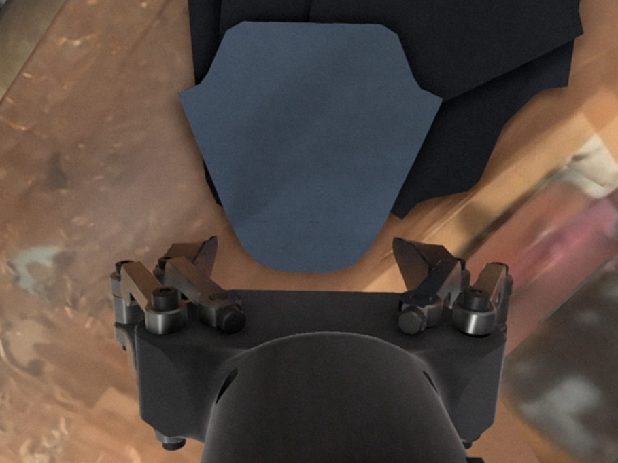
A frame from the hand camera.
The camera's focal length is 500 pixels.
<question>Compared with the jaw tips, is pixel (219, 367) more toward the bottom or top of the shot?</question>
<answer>Bottom.</answer>
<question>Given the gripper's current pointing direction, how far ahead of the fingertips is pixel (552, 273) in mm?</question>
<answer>12</answer>
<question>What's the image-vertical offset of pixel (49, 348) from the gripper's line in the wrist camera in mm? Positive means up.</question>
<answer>-66</answer>
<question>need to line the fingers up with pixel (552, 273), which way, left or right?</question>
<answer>right</answer>
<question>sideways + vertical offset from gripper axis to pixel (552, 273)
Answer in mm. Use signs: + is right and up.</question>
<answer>(130, -23)</answer>
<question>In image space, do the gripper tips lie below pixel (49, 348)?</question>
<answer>No.</answer>
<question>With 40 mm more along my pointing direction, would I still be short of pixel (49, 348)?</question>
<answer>No.</answer>
